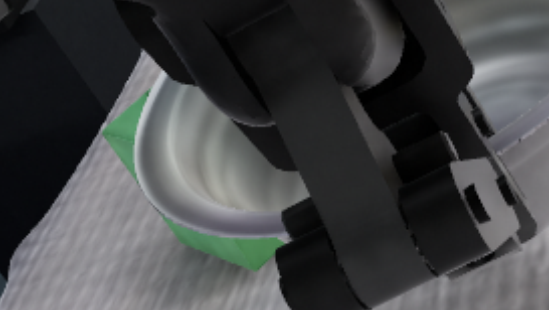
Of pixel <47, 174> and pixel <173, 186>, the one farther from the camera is pixel <47, 174>.
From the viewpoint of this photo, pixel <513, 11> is 36.7 centimeters away.
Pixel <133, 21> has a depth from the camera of 19.5 centimeters.
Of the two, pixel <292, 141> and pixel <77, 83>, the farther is pixel <77, 83>.
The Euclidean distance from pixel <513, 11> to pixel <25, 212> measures 58.1 centimeters.
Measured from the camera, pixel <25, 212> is 90.3 centimeters away.
